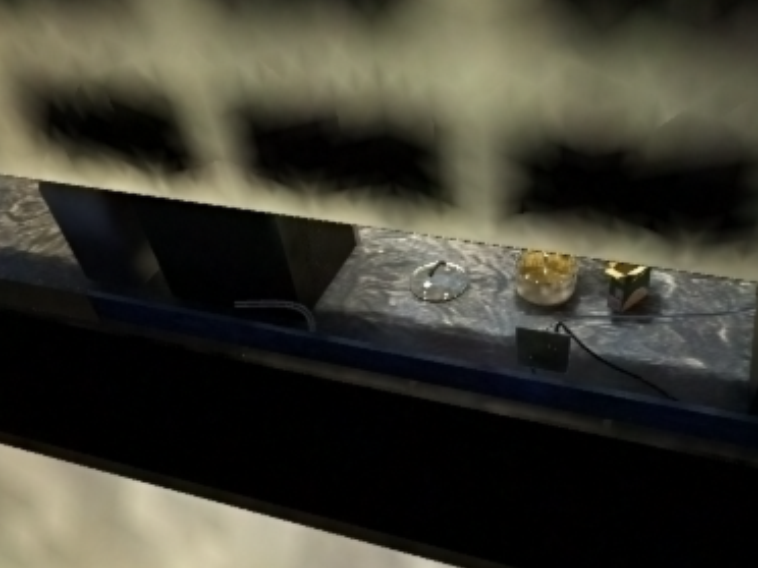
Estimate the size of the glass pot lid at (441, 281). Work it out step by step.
True size ~ 16.5 cm
Edges: (409, 281), (468, 281)
Size in the image = 468 - 409 = 59 px
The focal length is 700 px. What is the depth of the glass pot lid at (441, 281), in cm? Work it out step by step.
Distance from the camera = focal length * true size / size in the image = 700 * 16.5 / 59 = 195.8 cm
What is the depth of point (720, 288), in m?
1.880
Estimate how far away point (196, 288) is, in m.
1.932
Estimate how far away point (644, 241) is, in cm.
121.1
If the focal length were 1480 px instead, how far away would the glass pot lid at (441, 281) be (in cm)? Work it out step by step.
Distance from the camera = focal length * true size / size in the image = 1480 * 16.5 / 59 = 413.9 cm
